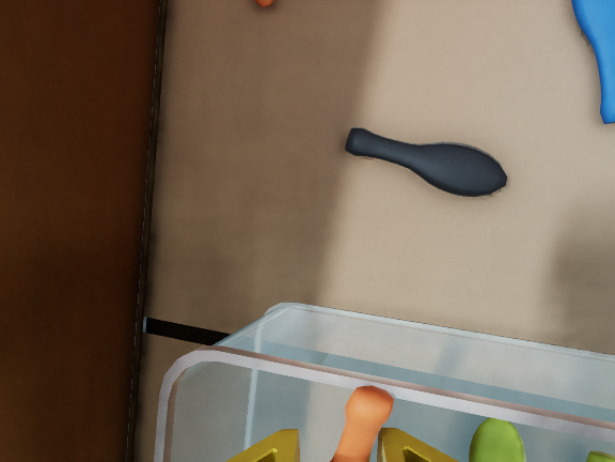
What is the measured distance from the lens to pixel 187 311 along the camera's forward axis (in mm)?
150

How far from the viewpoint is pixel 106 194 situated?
5.19 inches

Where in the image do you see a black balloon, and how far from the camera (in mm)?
(426,159), 120 mm

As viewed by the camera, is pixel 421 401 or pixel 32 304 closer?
pixel 421 401

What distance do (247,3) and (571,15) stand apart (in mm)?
99

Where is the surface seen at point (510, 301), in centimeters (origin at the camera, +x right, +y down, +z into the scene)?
(6.1, 2.1, 12.0)

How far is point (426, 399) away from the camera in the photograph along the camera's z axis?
0.08 metres

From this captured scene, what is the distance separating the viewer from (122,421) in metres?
0.15

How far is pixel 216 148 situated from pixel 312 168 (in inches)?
1.37

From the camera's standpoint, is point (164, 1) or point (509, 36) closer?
point (509, 36)

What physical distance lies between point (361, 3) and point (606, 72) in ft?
0.24

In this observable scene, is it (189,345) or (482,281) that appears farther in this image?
(189,345)

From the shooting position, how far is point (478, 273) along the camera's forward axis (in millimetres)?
122

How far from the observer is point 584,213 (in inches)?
4.48

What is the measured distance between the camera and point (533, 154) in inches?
4.59

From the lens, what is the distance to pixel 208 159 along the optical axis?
145mm

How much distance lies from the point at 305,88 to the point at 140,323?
10.0 centimetres

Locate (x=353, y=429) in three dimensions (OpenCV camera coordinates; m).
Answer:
(0.009, 0.038, 0.078)
